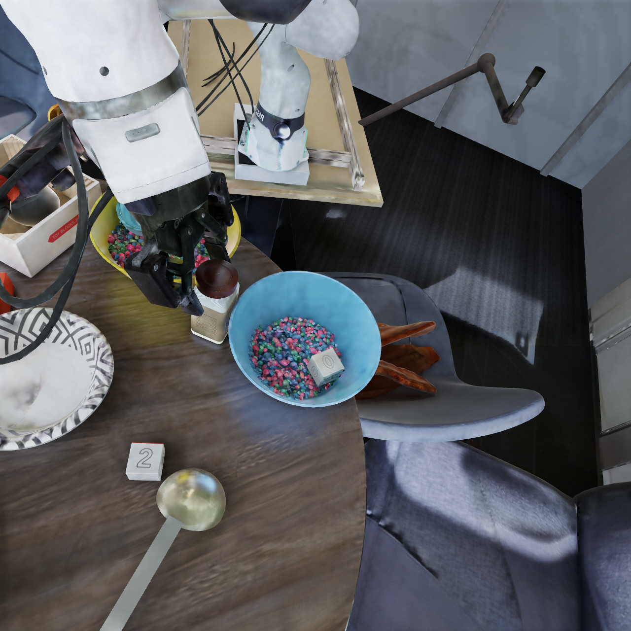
In this photo, does the blue bowl at (x=320, y=292) lie less than 20 cm from the point the shot was taken from?
Answer: no
In this photo, does point (x=165, y=309) lie less than 30 cm from the point the shot was taken from?
Answer: no
In this photo, does point (x=20, y=465) lie less than 18 cm from the point the shot was taken from?
Answer: no
In this photo, does point (x=55, y=377) lie less than 20 cm from the point the shot was taken from?
Answer: no
In this photo, does the number block at (x=145, y=459) lie less than 100 cm from the point the shot was taken from?
Answer: yes
In this photo, does point (x=279, y=567) lie less than 30 cm from the point the shot was taken from?
Answer: no
What's the camera depth reading for point (x=12, y=34), in centimeters? Round it.
Answer: 155
Which is nearer to us in this shot, point (x=446, y=311) or point (x=545, y=484)?
Answer: point (x=545, y=484)
